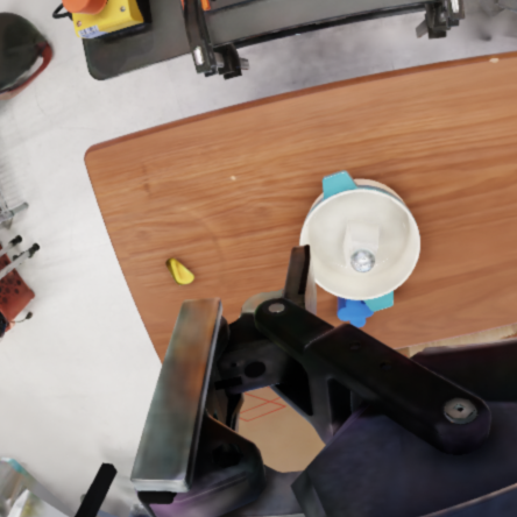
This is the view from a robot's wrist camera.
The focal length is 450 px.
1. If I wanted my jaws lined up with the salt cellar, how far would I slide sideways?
0.5cm to the left
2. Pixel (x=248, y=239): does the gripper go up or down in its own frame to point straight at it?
down
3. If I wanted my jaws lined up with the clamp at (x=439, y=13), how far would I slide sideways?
7.9cm to the right
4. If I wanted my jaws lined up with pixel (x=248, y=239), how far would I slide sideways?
13.9cm to the left
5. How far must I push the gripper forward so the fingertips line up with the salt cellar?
26.3cm
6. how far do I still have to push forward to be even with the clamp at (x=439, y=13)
35.1cm
